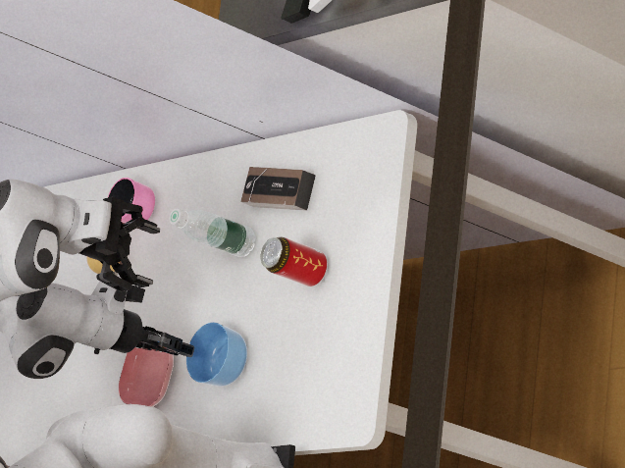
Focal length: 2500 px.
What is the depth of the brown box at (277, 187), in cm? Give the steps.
Physical size ≈ 7.3 cm
Edges: (276, 208), (279, 168)
Size in the image = sqrt((279 - 276)^2 + (208 - 168)^2) = 40 px
Depth = focal length * physical size / size in the image = 2500 * 7.3 / 40 = 456.2 cm
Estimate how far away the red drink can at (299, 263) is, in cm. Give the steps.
Physical size ≈ 12.0 cm
Edges: (262, 249), (325, 273)
Size in the image = sqrt((325 - 262)^2 + (273 - 249)^2) = 67 px
Depth = focal length * physical size / size in the image = 2500 * 12.0 / 67 = 447.8 cm
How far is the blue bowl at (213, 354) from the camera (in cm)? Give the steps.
Physical size ≈ 10.7 cm
Edges: (211, 384), (223, 325)
Size in the image = sqrt((223 - 211)^2 + (384 - 325)^2) = 60 px
Depth = focal length * physical size / size in the image = 2500 * 10.7 / 60 = 445.8 cm
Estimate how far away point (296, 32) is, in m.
4.18
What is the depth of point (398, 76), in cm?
433.2
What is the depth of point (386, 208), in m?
4.31
